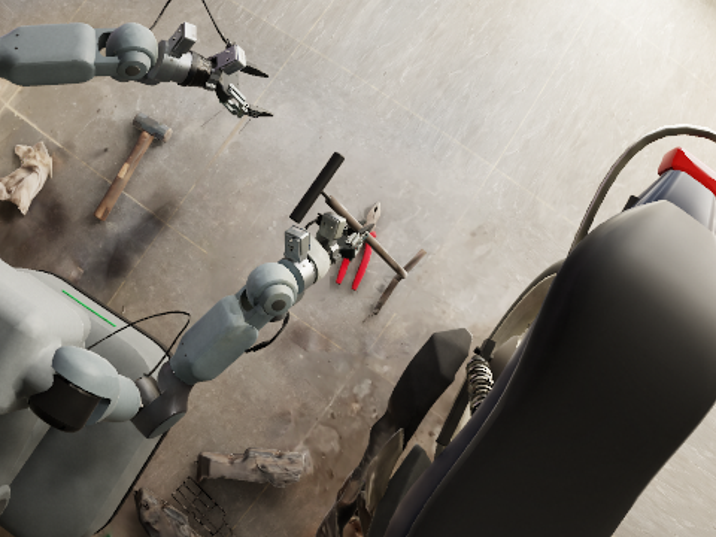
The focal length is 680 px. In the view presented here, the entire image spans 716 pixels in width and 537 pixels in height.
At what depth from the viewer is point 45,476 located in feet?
4.613

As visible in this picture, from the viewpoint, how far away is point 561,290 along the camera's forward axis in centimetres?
89.9

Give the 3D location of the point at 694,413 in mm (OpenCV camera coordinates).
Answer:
(480, 206, 878)

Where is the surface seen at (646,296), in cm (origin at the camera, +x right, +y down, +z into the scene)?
(39.3, 4.0, 87.3)

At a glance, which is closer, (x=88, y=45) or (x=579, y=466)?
(x=579, y=466)

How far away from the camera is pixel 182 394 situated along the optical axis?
1.276 meters

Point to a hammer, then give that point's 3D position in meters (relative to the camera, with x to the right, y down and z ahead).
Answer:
(152, 130), at (-0.535, -0.363, 1.708)

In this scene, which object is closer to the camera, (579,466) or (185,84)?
(579,466)

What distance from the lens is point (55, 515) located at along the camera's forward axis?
1.403m

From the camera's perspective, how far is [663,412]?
87.4 centimetres

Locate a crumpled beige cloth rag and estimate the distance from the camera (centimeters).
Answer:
[30,155], 170.8 centimeters

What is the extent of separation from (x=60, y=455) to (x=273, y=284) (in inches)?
27.06

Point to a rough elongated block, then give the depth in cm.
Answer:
(269, 466), 163.4 cm

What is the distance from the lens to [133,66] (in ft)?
3.546

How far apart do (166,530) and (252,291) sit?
80.5 centimetres

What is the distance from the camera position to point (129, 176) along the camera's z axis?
171.4cm

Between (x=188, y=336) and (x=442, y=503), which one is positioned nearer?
(x=442, y=503)

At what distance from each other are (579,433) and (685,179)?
0.440 m

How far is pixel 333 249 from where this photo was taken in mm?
1330

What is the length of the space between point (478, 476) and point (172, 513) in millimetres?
1039
